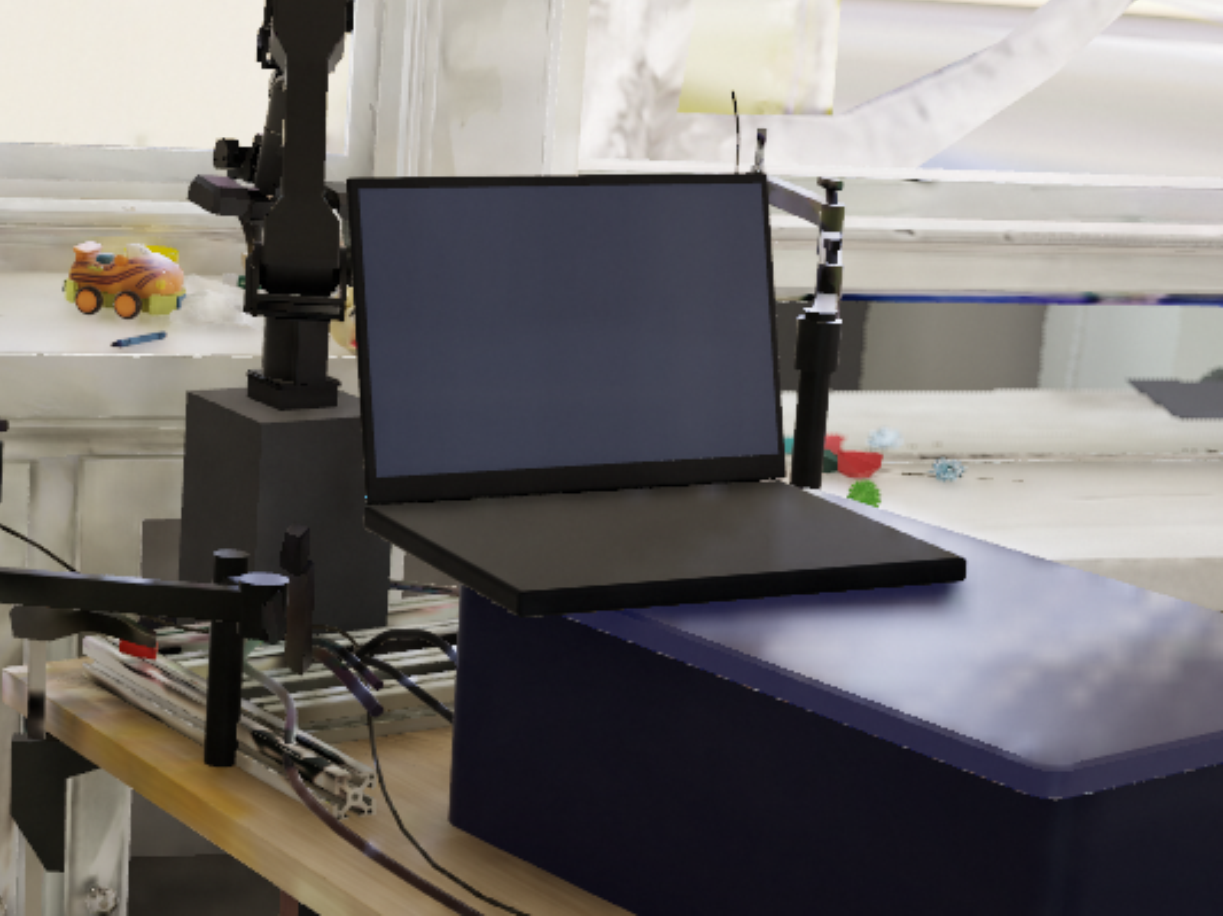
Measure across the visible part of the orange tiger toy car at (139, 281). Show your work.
Physical size ~ 11.9 cm
Endpoints: (67, 278), (183, 283)
Size in pixels = sqrt((183 - 67)**2 + (283 - 278)**2) = 116 px
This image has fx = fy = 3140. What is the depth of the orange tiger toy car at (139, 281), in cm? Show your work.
Depth = focal length * physical size / size in pixels = 3140 * 11.9 / 116 = 322.1 cm
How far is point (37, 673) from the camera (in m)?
2.65
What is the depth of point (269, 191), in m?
3.19
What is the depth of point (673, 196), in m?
2.48
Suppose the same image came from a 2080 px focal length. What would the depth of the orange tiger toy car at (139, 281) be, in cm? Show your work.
Depth = focal length * physical size / size in pixels = 2080 * 11.9 / 116 = 213.4 cm
